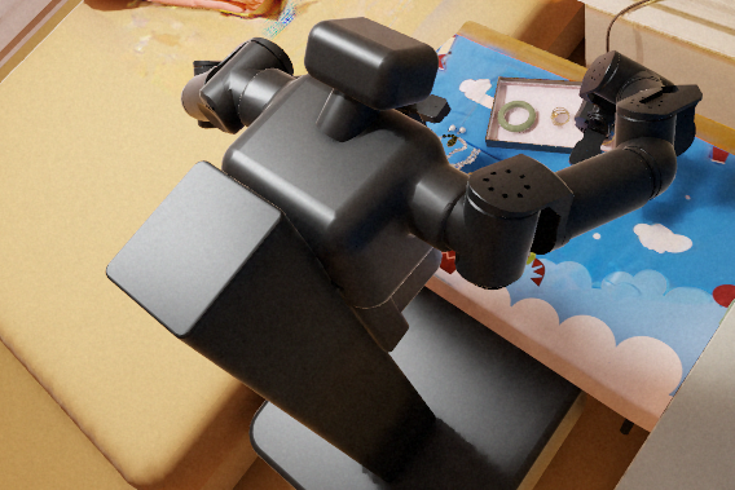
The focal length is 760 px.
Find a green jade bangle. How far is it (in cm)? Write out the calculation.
Location: (501, 113)
Edge pixels: (498, 116), (535, 116)
Apparent size = 535 - 498 = 37 px
Actual size ≈ 8.0 cm
Distance from the camera = focal length × actual size / apparent size = 760 × 8.0 / 37 = 164.3 cm
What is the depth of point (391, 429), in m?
1.473
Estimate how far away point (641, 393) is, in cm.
136.0
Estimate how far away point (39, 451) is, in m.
2.292
